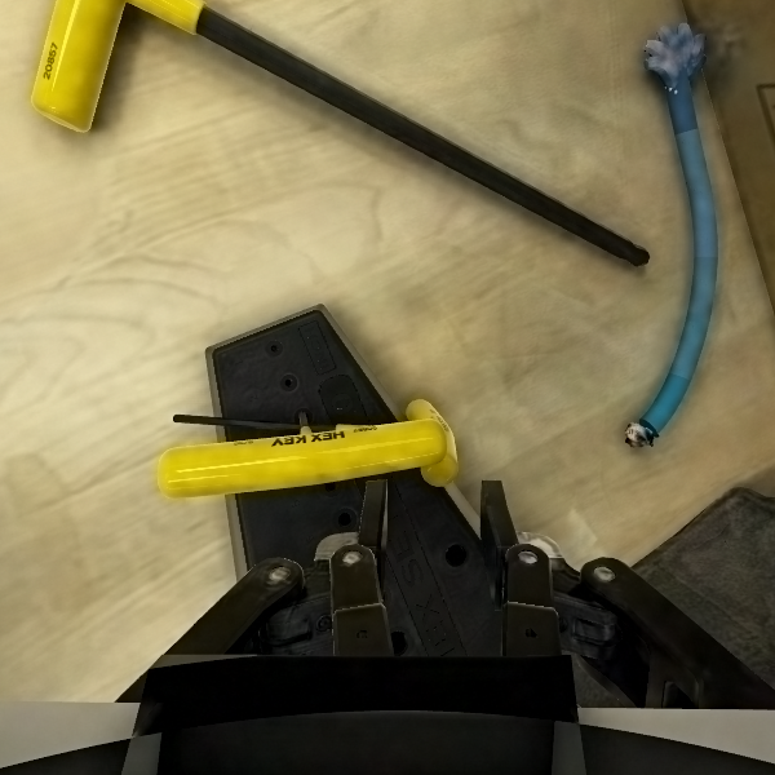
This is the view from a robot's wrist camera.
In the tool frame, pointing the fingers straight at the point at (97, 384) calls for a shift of 14.2 cm to the left and 2.5 cm up.
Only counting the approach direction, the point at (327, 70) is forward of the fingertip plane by 10.6 cm.
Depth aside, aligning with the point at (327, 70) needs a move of 4.7 cm to the left and 15.9 cm up.
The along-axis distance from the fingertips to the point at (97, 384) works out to 5.0 cm.
